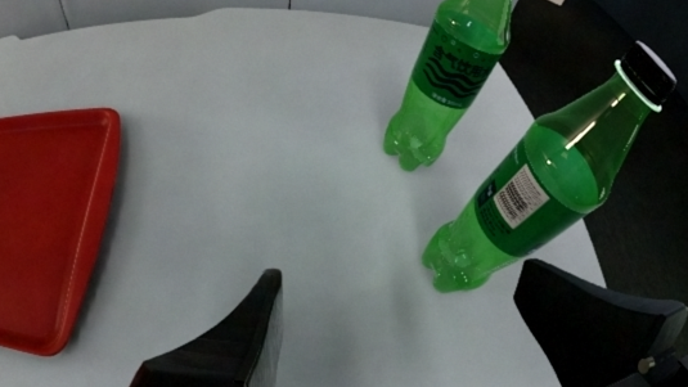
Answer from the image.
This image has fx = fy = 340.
how much to nudge the hand left or right for the red tray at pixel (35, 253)
No need to be exact.
Answer:
left: 29cm
How much further along its pointing direction must the tool tip go to reach the level of the red tray? No need to be exact.
Answer:
about 11cm
Check the distance from my fingertips to the spot at pixel (107, 280). No need to be exact.
Answer:
about 24cm
